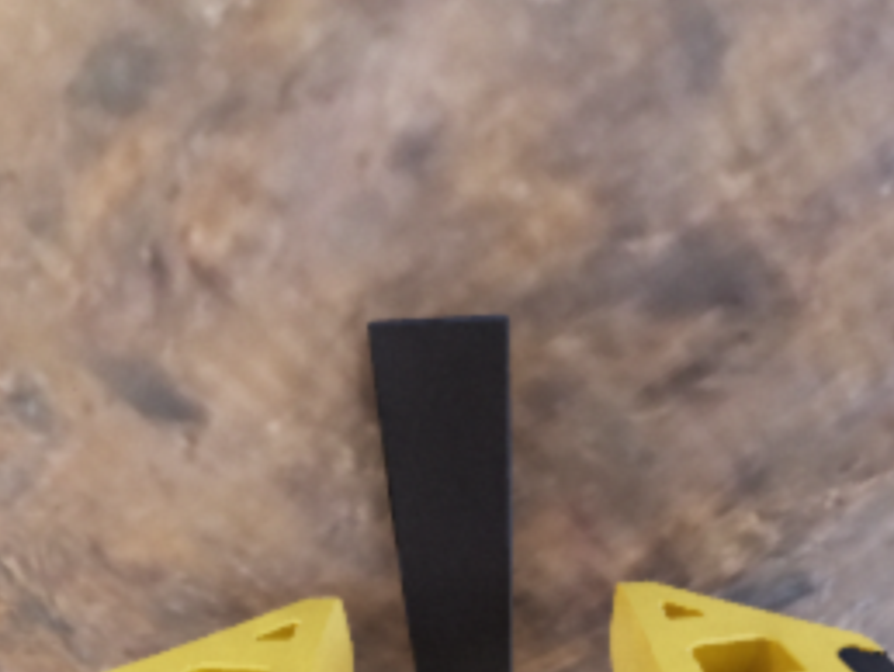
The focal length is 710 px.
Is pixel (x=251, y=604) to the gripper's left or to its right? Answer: Left
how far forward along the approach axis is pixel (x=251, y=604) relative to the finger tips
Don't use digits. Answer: Six millimetres
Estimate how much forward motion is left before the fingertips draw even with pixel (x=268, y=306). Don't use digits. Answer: Six millimetres
